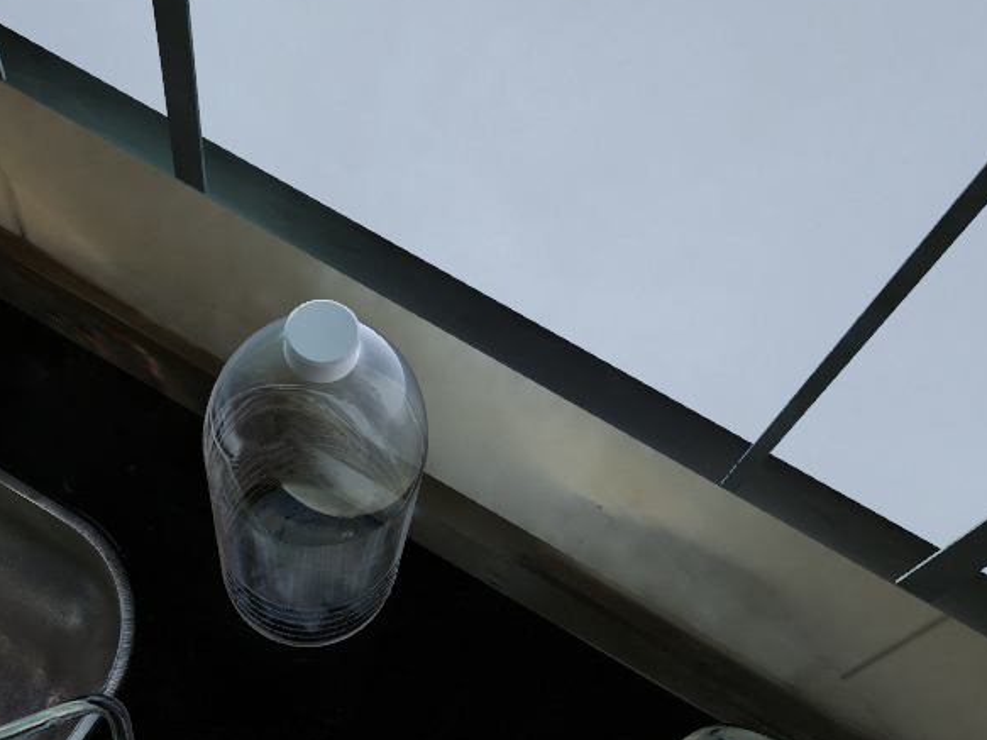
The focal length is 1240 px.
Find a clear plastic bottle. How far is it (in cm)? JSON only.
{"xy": [302, 481], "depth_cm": 53.5}
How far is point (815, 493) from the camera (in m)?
0.61
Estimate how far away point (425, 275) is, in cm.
63.2
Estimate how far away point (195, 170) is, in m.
0.62
